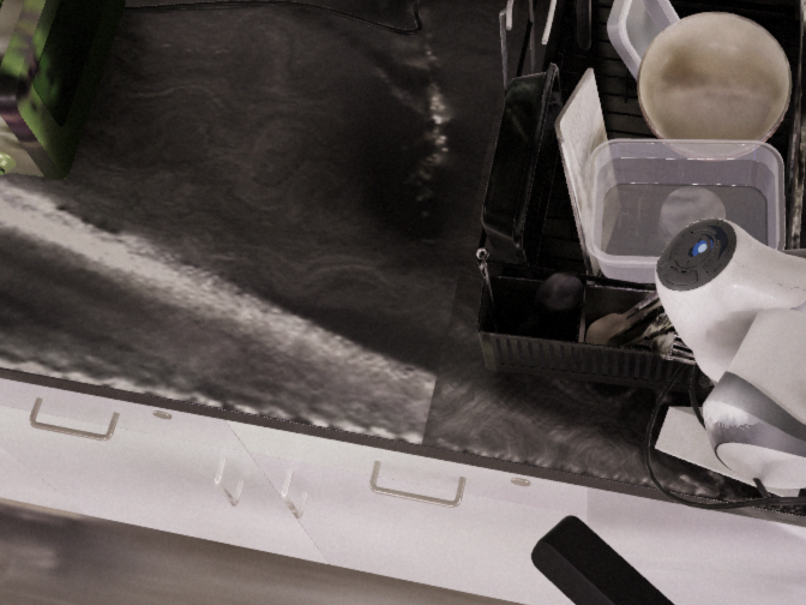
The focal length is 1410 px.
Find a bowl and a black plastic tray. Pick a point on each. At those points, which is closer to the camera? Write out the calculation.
Bowl: at (690, 89), depth ≈ 143.3 cm
Black plastic tray: at (517, 187), depth ≈ 127.4 cm
Compare the depths: 127.4 < 143.3
Answer: black plastic tray
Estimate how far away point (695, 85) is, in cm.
143.3
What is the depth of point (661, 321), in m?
1.27
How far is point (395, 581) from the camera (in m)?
2.22
